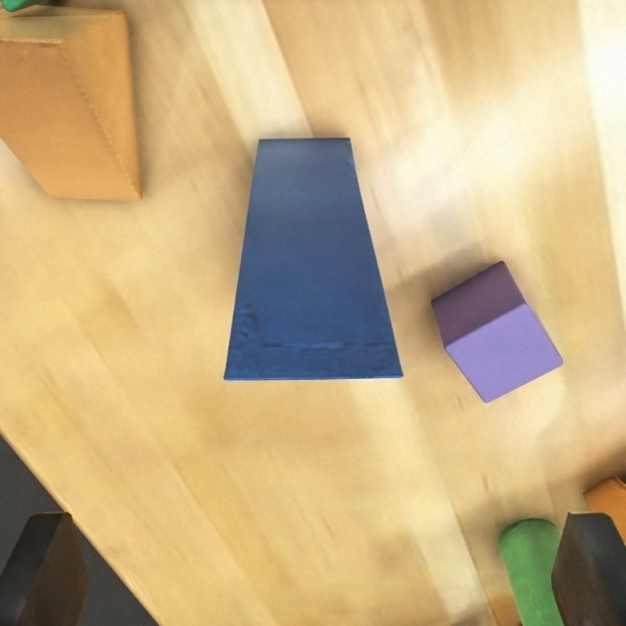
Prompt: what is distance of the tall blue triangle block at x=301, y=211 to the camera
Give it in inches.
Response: ~7.8 inches.

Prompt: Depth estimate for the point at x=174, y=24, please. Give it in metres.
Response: ~0.236 metres.

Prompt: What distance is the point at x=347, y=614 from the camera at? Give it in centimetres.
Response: ~42.0 centimetres.

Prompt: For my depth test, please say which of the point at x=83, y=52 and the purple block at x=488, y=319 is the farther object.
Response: The purple block at x=488, y=319.

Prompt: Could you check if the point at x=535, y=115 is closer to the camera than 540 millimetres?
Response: Yes.

